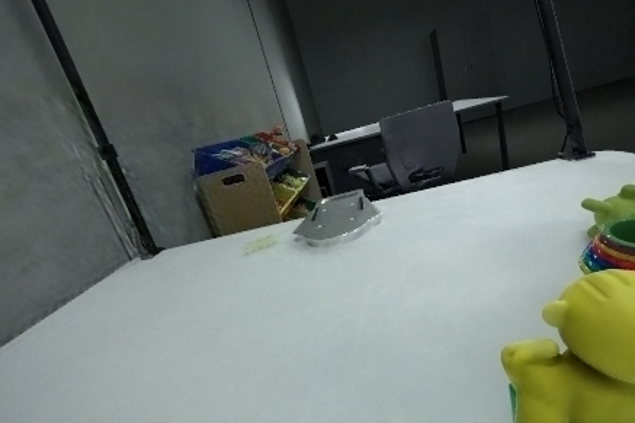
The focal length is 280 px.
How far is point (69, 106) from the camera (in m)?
0.731
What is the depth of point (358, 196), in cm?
71.8
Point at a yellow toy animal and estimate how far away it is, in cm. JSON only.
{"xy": [609, 387], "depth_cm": 11.8}
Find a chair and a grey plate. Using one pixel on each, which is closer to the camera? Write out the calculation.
Chair: at (409, 137), depth ≈ 152.0 cm
Grey plate: at (353, 211), depth ≈ 62.4 cm
Depths: 62.4 < 152.0
Answer: grey plate
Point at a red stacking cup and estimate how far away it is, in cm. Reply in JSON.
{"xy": [622, 263], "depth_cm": 21.6}
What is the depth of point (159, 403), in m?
0.292
